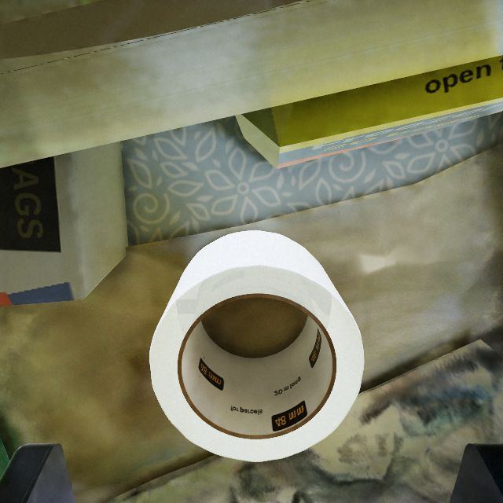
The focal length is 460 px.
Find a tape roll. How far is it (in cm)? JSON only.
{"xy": [195, 391], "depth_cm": 13.3}
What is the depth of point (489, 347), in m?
0.166
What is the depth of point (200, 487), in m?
0.174
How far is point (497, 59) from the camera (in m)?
0.085
